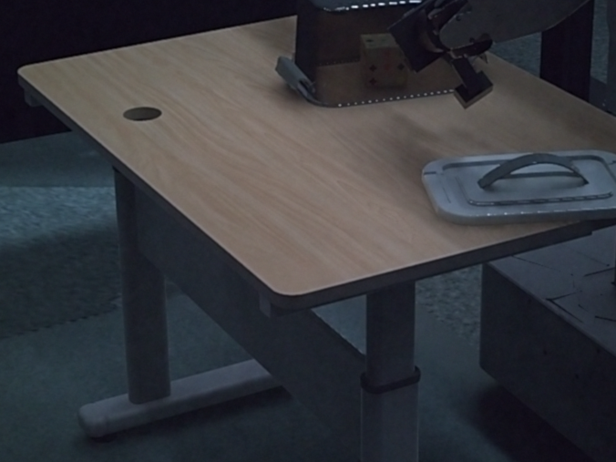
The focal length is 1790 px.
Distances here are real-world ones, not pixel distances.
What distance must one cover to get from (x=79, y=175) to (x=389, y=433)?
1.751m

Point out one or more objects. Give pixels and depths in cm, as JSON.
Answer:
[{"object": "box lid", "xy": [516, 184], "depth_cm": 207.3}]

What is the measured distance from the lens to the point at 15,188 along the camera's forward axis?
358.5 centimetres

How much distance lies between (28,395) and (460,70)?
3.338ft

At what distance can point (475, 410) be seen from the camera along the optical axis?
278.4 centimetres

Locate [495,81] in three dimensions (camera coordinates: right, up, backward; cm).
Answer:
(25.0, 20.0, -239.9)

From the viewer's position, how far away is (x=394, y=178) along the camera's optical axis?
211.1 cm

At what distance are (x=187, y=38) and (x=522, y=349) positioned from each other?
0.675m

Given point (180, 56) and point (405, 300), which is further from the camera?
point (180, 56)

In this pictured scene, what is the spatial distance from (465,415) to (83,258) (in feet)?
2.851

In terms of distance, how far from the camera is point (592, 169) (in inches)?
82.52

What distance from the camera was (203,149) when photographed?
219.8 centimetres

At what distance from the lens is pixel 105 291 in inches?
124.78

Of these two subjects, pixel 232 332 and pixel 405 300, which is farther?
pixel 232 332

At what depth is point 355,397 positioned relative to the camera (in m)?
2.069

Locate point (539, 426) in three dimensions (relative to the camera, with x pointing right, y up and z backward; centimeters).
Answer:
(35.3, -29.9, -273.8)

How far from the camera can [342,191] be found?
207.8cm
